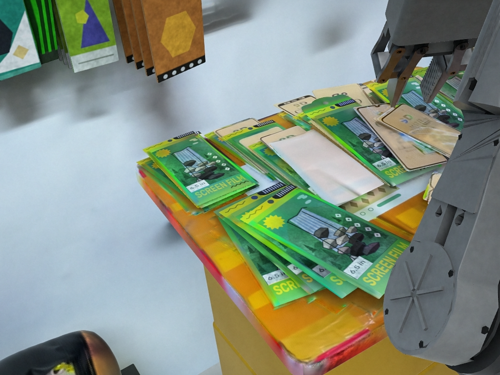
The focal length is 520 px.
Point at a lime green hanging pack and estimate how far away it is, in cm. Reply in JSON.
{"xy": [94, 29], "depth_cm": 90.6}
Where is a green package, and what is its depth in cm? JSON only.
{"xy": [377, 254], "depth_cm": 55.3}
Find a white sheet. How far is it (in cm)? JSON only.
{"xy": [332, 164], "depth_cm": 71.7}
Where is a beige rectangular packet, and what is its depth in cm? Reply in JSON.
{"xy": [417, 121], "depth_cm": 77.1}
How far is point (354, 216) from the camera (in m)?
0.607
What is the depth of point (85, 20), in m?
0.891
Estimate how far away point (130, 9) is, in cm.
94.7
